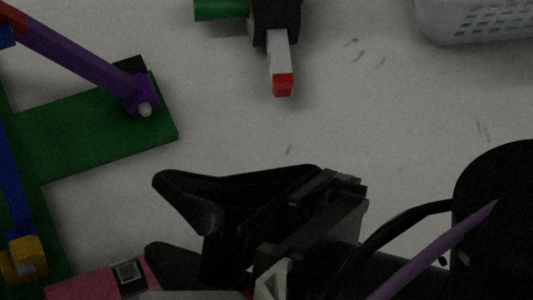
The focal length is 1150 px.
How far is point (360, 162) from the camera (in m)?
0.686
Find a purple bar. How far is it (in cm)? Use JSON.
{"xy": [95, 67], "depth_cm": 62.6}
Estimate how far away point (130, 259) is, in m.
0.634
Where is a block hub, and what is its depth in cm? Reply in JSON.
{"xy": [282, 71], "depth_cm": 67.6}
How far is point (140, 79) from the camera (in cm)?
67.0
